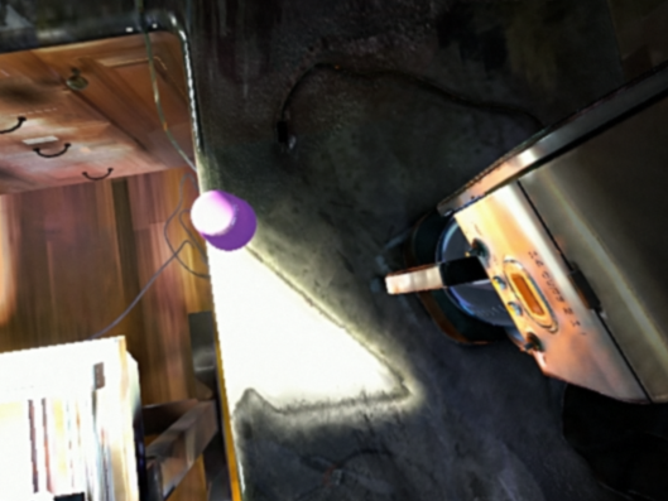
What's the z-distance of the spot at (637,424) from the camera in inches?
approx. 21.4 in
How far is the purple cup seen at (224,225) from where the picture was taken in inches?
approx. 19.7 in
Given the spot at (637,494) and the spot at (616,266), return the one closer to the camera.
the spot at (616,266)
